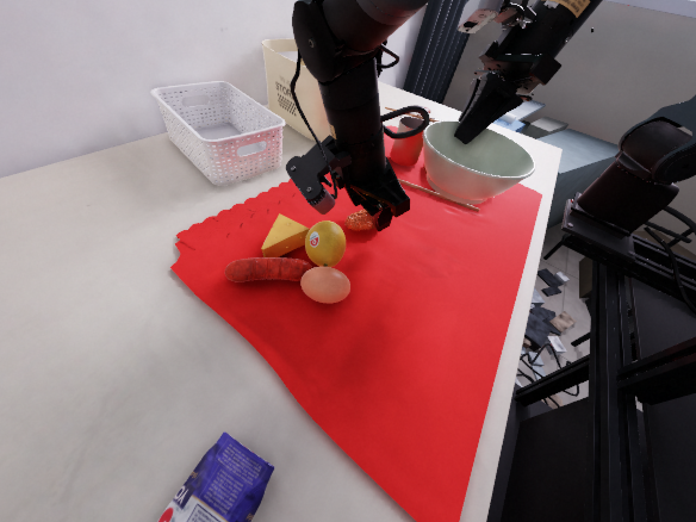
Depth order question: does the yellow lemon @ (327,254) come after the white basket @ (216,150) going away from the camera? True or false?
false

Range to the red brown sausage @ (259,269)? [cm] Leave out the unit.
31.6

Work out how far the yellow cheese wedge @ (292,236) is from the camera's viewpoint. [cm] Leave out the unit.
35.2

When you look at this photo, can you tell me which of the two, the light green bowl @ (485,176) or the surface at (241,61), is positioned farther away from the camera that took it?
surface at (241,61)

Does the surface at (292,104) sit beyond the 39 centimetres mark from the camera? True or false?
true

